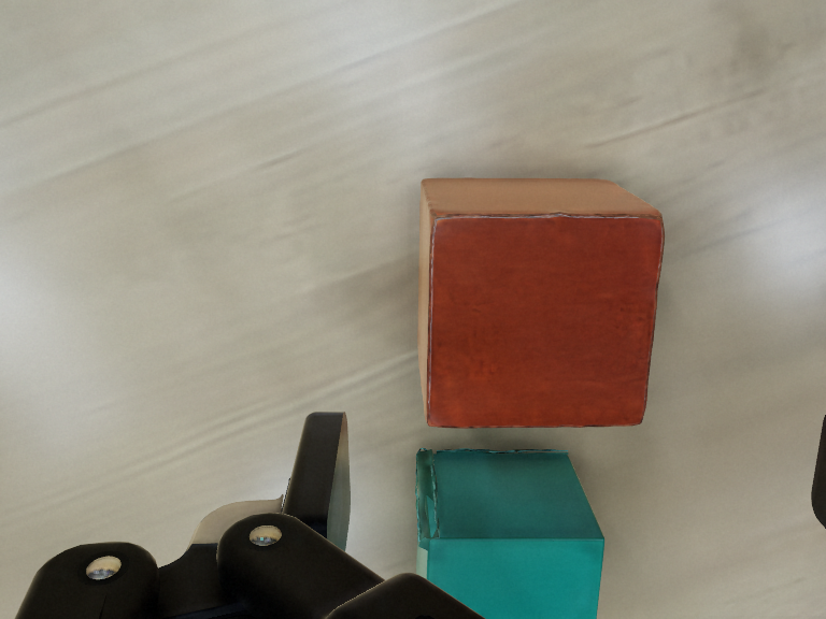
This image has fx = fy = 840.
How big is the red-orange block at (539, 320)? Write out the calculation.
Real span ≈ 6.3 cm
Edge pixels: (539, 427), (541, 178)
Span in pixels = sqrt((541 - 539)^2 + (427 - 178)^2) = 249 px
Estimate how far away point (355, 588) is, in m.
0.10
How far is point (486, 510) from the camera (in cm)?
21.9
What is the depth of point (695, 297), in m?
0.24
